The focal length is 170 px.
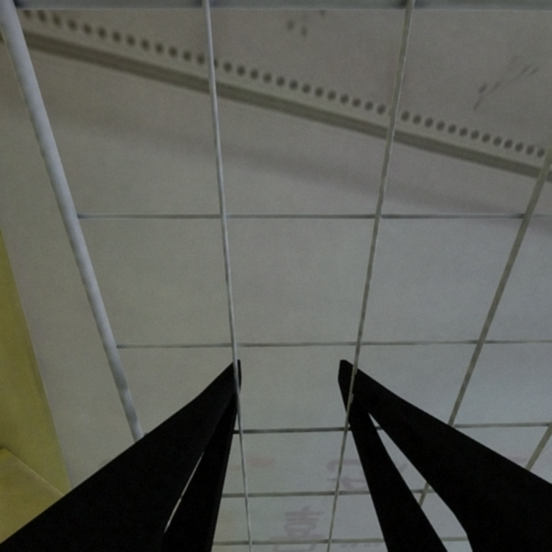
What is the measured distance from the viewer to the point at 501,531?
2.8 centimetres

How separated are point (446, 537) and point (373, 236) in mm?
210

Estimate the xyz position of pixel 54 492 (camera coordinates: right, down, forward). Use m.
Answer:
(-0.195, 0.191, 0.154)

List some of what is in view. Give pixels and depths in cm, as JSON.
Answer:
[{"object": "wire grid panel", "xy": [24, 81], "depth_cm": 4.5}]

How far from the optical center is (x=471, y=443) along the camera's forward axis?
4.1 centimetres

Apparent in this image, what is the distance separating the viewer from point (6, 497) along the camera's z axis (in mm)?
149

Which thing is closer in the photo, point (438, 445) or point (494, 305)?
point (438, 445)

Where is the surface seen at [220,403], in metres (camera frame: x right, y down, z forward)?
(-0.019, 0.045, 0.061)

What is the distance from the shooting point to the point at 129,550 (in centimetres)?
2.5

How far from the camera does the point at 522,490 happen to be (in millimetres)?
31

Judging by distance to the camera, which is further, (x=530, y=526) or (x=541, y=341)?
(x=541, y=341)

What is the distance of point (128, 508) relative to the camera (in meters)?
0.029

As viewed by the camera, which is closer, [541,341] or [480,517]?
[480,517]

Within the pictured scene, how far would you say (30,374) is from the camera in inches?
7.66

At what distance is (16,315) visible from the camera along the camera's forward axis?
0.179 meters

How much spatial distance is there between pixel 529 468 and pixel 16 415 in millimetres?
426

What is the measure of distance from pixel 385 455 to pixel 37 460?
1.275ft
